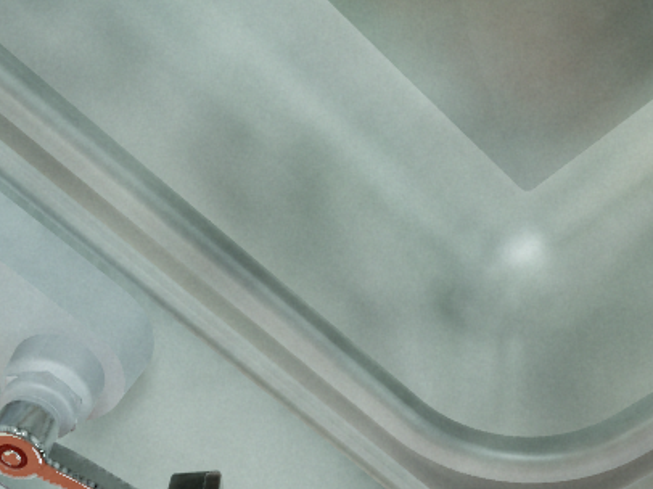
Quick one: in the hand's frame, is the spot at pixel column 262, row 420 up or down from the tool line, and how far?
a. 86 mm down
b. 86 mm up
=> a
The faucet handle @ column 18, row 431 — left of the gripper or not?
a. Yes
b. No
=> a
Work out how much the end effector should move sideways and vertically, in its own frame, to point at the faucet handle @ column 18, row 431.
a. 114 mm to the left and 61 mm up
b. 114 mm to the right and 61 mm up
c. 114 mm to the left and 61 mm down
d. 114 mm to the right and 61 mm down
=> c
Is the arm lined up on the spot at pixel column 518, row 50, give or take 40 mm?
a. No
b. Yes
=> a
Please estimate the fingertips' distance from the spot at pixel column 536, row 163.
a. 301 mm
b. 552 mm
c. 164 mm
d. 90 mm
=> a
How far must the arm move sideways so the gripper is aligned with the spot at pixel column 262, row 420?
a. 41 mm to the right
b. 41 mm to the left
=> b
